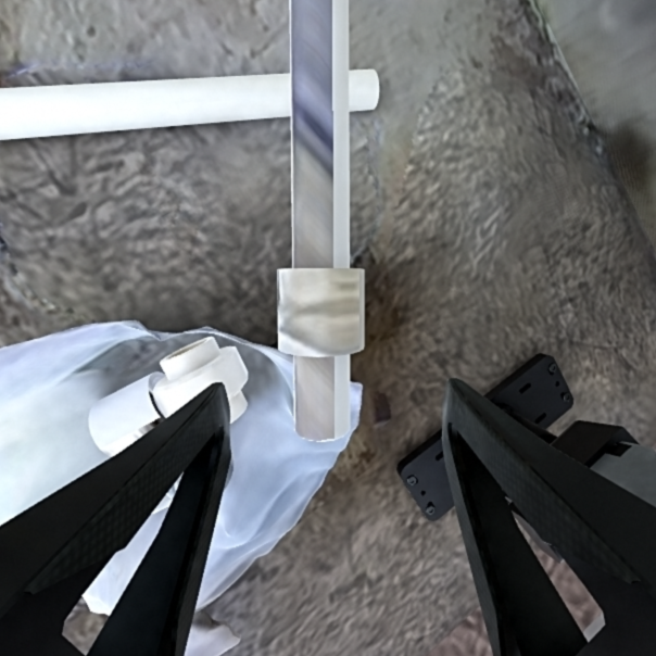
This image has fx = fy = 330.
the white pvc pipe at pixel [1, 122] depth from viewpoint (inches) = 8
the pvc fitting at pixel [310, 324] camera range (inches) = 5
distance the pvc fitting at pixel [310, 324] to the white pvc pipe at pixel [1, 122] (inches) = 10
